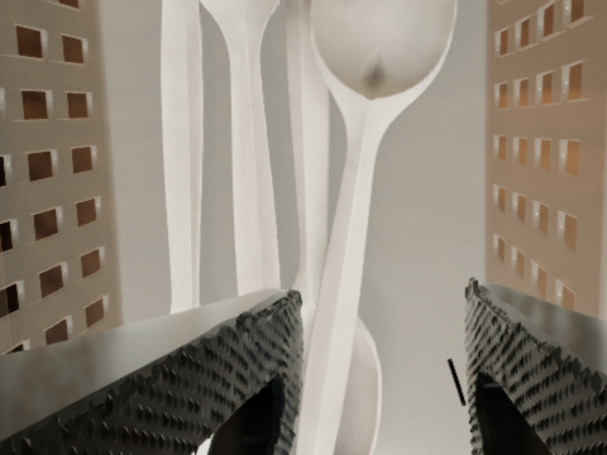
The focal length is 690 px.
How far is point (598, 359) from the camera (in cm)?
4.9
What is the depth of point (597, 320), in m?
0.063
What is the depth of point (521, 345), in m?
0.062
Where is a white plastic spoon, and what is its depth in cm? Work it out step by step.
Pixel: (185, 118)
Edge pixels: (163, 157), (202, 157)
Size in pixels = 202 - 163 = 39 px
Real size ≈ 1.1 cm
Distance = focal length × real size / size in pixels = 690 × 1.1 / 39 = 19.5 cm
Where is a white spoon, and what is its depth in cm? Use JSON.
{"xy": [380, 77], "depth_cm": 18.6}
